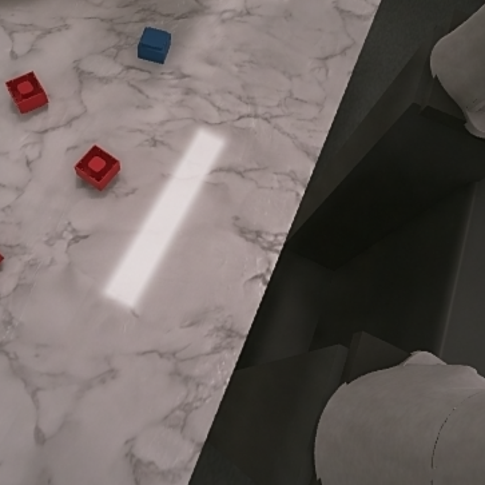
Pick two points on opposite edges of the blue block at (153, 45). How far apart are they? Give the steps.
True size ≈ 3.7 cm
Opposite edges: (150, 61), (158, 29)
Size in the image = √((158 − 150)² + (61 − 29)²) = 33 px
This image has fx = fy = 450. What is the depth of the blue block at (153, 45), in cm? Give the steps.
Depth = focal length × true size / size in the image = 450 × 3.7 / 33 = 50.5 cm
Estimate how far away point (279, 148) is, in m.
0.497
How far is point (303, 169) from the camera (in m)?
0.489
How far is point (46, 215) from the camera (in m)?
0.444
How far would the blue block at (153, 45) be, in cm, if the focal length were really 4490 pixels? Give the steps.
Depth = focal length × true size / size in the image = 4490 × 3.7 / 33 = 503.4 cm
